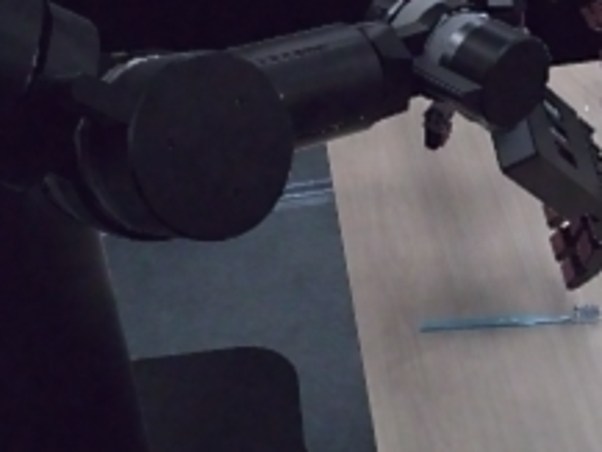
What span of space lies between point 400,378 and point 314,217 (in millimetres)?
1338

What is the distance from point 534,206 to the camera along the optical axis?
1.41 m

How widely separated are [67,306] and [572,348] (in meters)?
0.50

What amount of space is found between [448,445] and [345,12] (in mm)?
1695

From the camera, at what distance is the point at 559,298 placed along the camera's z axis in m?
1.27

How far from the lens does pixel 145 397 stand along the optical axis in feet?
5.04

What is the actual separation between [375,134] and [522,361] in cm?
47.1

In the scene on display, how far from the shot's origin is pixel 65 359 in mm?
1149

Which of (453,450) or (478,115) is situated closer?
(478,115)

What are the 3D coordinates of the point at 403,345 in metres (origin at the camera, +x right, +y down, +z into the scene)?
(0.105, 0.121, 1.235)

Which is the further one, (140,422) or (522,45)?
(140,422)

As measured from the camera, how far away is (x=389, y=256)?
1358 mm

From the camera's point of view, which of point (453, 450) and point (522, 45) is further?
point (453, 450)

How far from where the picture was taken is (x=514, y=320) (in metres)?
1.24

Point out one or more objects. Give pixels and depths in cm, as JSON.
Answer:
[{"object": "light blue toothbrush", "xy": [581, 314], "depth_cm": 122.7}]

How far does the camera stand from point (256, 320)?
2.27 metres

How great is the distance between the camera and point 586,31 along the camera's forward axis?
2697 millimetres

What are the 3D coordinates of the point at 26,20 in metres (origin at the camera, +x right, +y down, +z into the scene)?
(-0.133, -0.100, 0.578)
